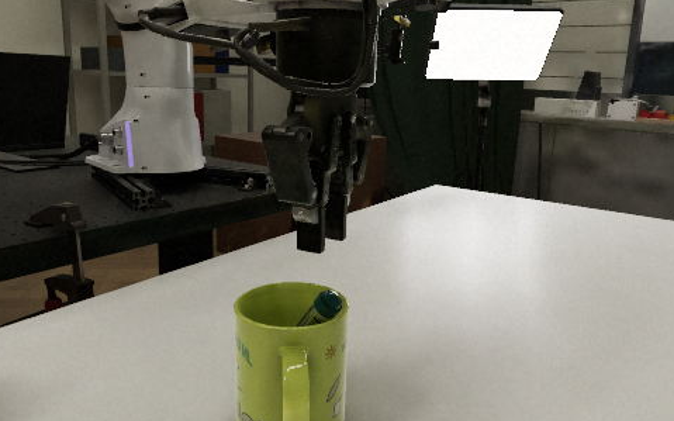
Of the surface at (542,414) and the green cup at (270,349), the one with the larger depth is the surface at (542,414).
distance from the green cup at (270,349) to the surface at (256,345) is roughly 1 cm
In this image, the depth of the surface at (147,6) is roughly 84 cm.
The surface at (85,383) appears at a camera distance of 47 cm.
